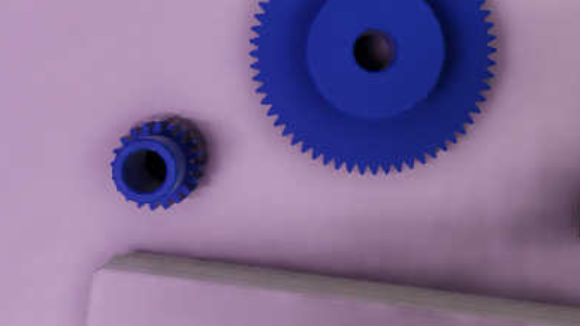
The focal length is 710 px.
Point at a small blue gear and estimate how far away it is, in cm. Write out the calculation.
Location: (136, 175)
Opposite edges: (153, 121), (163, 207)
Size in pixels = √((163 − 153)² + (207 − 121)²) = 87 px
True size ≈ 2.2 cm
Depth = focal length × true size ÷ size in pixels = 710 × 2.2 ÷ 87 = 18.0 cm
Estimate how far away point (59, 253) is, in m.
0.19
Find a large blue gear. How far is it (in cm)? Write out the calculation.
Location: (380, 117)
Opposite edges: (251, 51), (495, 51)
Size in pixels = 495 − 251 = 244 px
True size ≈ 6.2 cm
Depth = focal length × true size ÷ size in pixels = 710 × 6.2 ÷ 244 = 18.0 cm
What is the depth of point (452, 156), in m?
0.19
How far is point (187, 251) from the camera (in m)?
0.19
